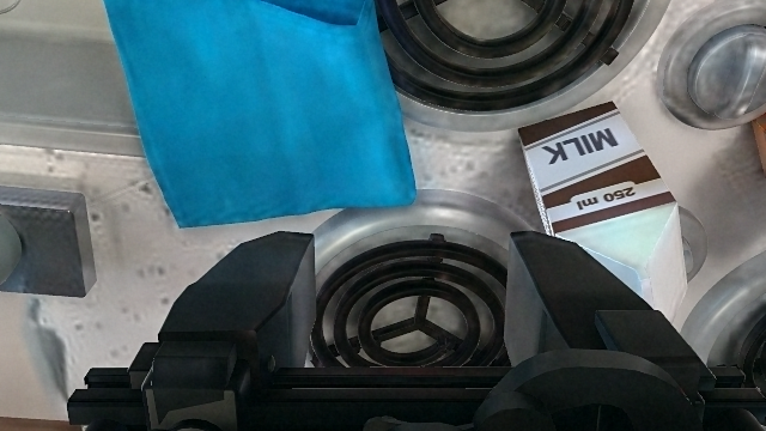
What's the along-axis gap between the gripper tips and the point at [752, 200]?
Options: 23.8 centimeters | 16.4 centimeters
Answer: 16.4 centimeters
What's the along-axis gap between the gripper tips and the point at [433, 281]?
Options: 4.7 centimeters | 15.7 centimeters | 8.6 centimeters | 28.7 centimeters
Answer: 15.7 centimeters
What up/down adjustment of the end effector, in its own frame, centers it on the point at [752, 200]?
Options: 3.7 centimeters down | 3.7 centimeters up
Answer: 3.7 centimeters down
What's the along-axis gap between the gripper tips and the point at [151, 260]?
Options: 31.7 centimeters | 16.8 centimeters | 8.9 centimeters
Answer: 16.8 centimeters
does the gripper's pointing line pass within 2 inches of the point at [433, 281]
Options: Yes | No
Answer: No
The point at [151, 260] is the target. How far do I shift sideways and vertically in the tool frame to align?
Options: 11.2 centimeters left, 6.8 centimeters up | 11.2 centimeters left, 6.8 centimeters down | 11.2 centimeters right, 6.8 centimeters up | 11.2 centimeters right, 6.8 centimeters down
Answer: 11.2 centimeters left, 6.8 centimeters down
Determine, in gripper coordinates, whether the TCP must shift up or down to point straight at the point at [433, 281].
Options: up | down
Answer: down
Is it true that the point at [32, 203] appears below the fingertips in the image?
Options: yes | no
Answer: no
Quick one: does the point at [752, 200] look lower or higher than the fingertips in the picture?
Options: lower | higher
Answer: higher
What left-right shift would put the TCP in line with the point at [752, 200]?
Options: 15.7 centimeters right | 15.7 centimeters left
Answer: 15.7 centimeters right
